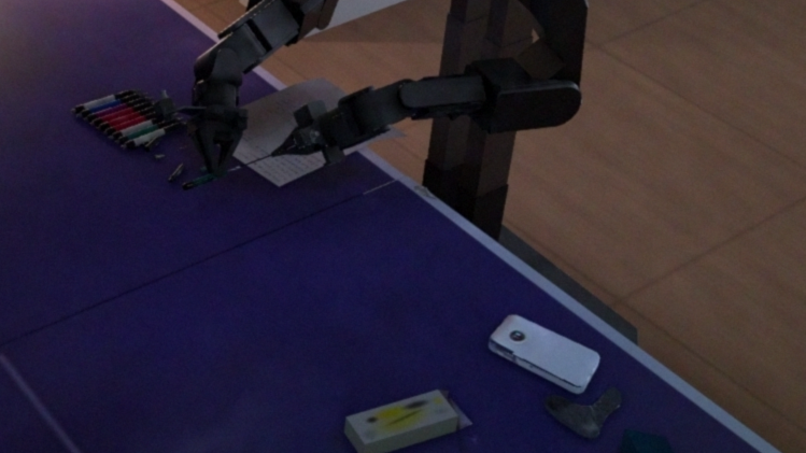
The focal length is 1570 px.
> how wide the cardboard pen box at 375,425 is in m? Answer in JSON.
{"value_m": 0.06}
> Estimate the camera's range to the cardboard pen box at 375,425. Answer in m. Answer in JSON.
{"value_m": 2.09}
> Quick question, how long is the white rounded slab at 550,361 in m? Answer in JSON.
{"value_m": 0.15}
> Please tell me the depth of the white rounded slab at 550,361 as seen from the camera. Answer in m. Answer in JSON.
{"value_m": 2.22}
